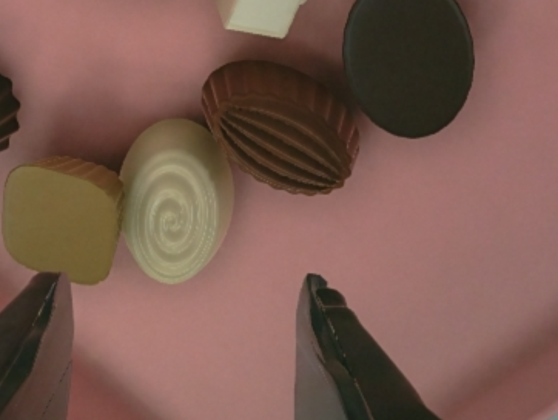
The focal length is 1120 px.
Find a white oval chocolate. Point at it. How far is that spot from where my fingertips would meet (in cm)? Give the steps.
Where the fingertips would meet: at (197, 254), depth ≈ 14.0 cm
White oval chocolate: at (199, 201), depth ≈ 25.0 cm
Forward = object depth - fingertip depth = 25.0 - 14.0 = 11.0 cm
Right of the fingertips ≈ 0.0 cm
Down from the fingertips ≈ -0.2 cm
Distance = √(forward² + right² + down²) = √(11.0² + 0.0² + (-0.2)²) = 11.0 cm
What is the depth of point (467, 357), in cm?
27.7
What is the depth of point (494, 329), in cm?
27.3
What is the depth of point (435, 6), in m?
0.226
